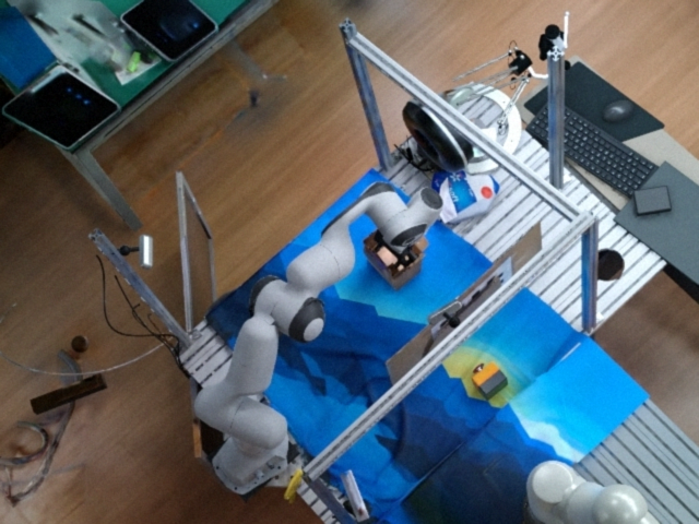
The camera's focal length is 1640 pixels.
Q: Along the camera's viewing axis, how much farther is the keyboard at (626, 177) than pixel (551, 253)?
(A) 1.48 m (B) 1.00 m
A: B
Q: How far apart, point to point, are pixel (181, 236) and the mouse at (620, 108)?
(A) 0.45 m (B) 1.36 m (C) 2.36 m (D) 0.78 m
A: B
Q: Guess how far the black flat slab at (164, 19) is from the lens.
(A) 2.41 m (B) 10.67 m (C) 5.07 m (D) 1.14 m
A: C
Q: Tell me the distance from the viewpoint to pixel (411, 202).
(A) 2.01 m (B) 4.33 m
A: B
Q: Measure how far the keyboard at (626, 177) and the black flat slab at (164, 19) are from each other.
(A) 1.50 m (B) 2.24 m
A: A
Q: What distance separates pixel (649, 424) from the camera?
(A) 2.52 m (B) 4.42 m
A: B
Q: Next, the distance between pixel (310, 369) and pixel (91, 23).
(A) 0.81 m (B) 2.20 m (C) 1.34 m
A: C
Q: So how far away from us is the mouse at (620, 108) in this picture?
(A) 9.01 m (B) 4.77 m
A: B
